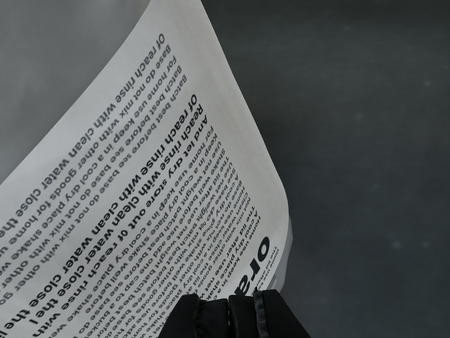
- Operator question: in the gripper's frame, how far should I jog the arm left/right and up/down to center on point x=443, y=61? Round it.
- Right 13 centimetres, down 2 centimetres
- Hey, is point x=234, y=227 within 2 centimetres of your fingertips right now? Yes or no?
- No
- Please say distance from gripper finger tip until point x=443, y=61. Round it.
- Approximately 25 centimetres
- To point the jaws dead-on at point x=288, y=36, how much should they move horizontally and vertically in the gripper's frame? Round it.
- Right 5 centimetres, down 2 centimetres
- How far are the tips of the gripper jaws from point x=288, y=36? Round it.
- Approximately 28 centimetres
